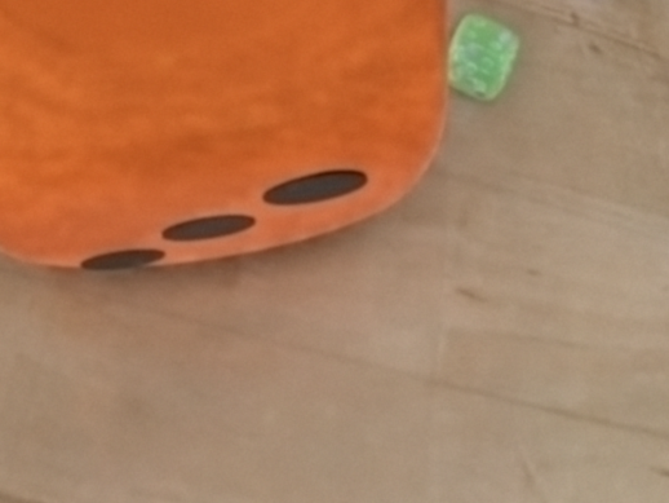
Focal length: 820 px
Depth reading at the tiny green die @ (479, 47)? Give it in meters. Roughly is fine. Reply in plain English. -> Maybe 0.18m.
Depth reading at the large orange die @ (109, 35)? Give it in meters. Roughly is fine. Reply in plain English. -> Maybe 0.10m.
Depth reading at the point at (7, 427)? Give it in meters. Roughly is fine. Reply in plain English. -> Maybe 0.16m.
Depth reading at the point at (242, 135)? Give it in meters. Roughly is fine. Reply in plain English. -> Maybe 0.10m.
Depth reading at the point at (265, 230)? Give it in meters. Roughly is fine. Reply in plain English. -> Maybe 0.15m.
Depth reading at the point at (255, 334)? Give it in meters. Roughly is fine. Reply in plain English. -> Maybe 0.17m.
